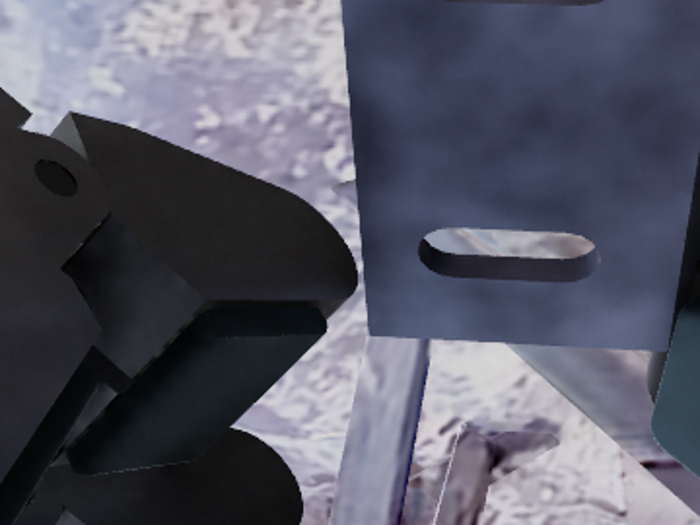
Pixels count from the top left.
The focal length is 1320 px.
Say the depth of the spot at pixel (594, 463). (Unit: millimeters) 1552 mm
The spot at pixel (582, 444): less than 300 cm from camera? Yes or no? yes
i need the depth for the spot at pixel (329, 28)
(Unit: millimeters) 1128 mm
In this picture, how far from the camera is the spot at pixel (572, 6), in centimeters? 9.9 cm
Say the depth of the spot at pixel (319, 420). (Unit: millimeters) 1569 mm
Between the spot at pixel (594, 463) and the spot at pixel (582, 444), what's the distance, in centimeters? 4.0 cm
